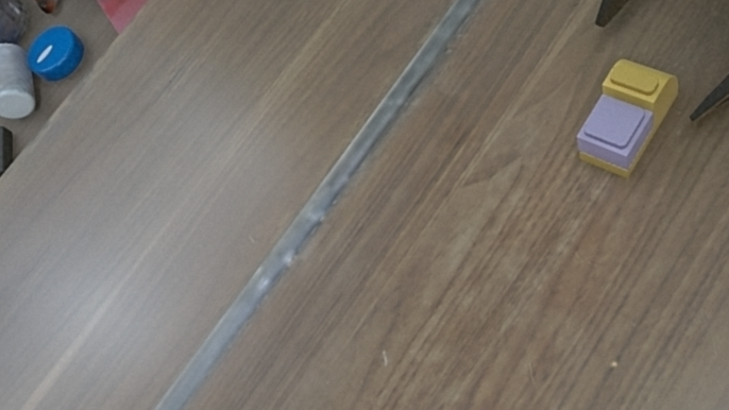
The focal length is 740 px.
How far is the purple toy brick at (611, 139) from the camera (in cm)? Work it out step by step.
Actual size ~ 3.5 cm
Endpoints: (603, 160), (626, 102)
Apparent size = sqrt((626 - 603)**2 + (160 - 102)**2) = 62 px
Depth = focal length * actual size / apparent size = 740 * 3.5 / 62 = 41.8 cm
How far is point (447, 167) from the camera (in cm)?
48.5
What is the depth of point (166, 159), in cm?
56.5
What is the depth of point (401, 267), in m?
0.47
